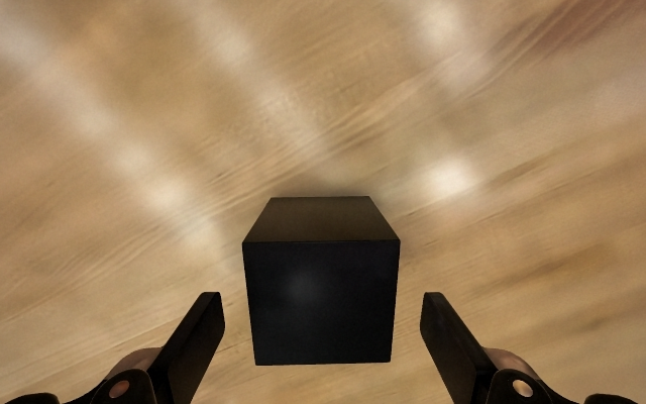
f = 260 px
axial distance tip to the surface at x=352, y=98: 59 mm.
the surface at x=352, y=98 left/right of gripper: Right.
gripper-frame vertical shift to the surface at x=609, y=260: Down 19 mm.
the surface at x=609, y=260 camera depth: 187 mm.
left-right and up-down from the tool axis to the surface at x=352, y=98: Right 18 mm, up 90 mm.
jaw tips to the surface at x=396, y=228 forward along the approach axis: 59 mm.
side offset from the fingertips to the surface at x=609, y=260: Right 208 mm.
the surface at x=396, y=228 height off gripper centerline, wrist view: Up 6 mm.
